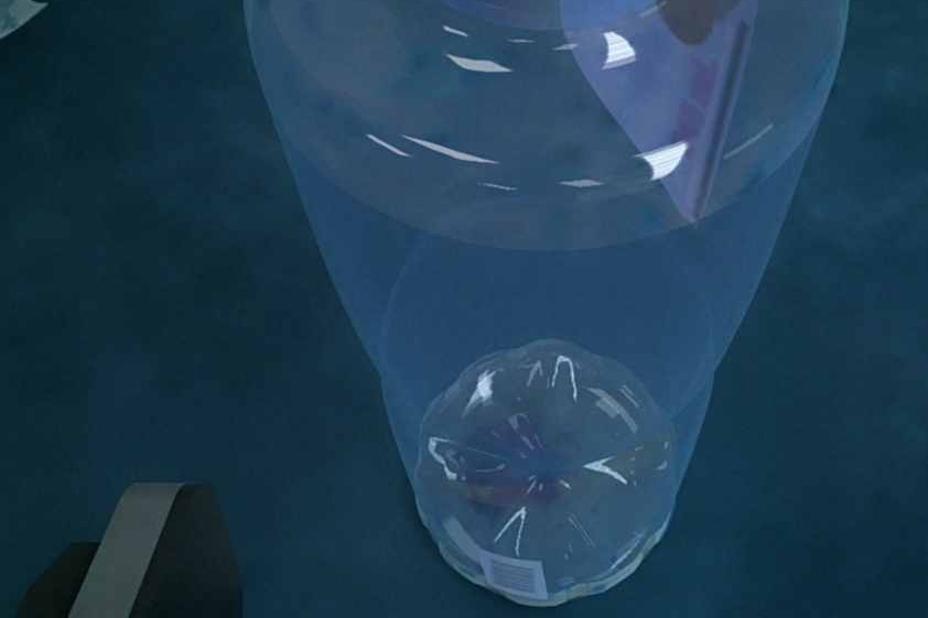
[request] Looking at this frame, should the TCP go left to align with the surface at (730,589)?
[reply] no
[request] From fingertips to the surface at (150,14), what's the distance?
[reply] about 24.0 cm
[request] Give the along-axis distance from the fingertip plane to the surface at (730,589).
[reply] about 5.7 cm
